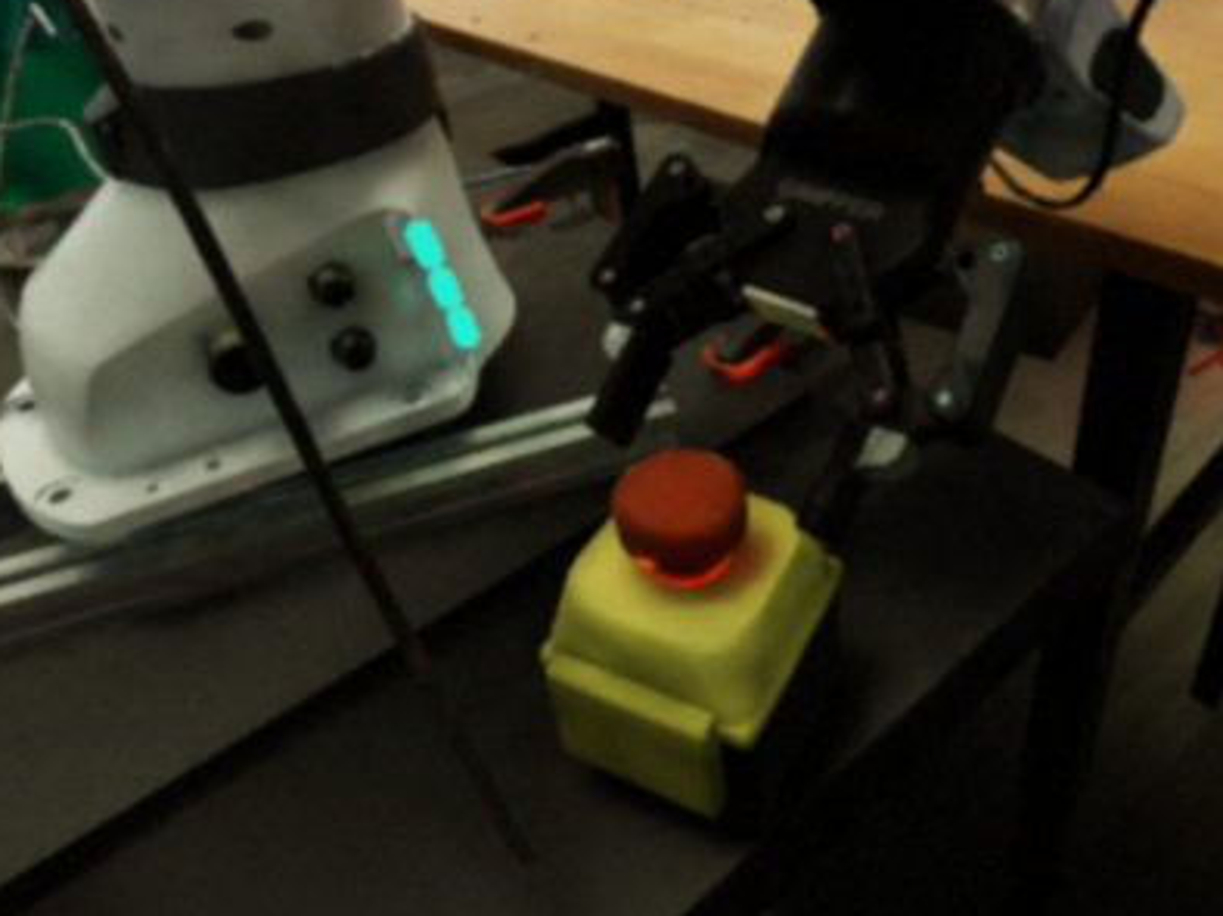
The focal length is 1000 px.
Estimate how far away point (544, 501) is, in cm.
43.8
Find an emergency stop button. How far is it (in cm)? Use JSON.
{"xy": [724, 610], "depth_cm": 30.6}
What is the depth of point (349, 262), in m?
0.392
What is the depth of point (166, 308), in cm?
36.7
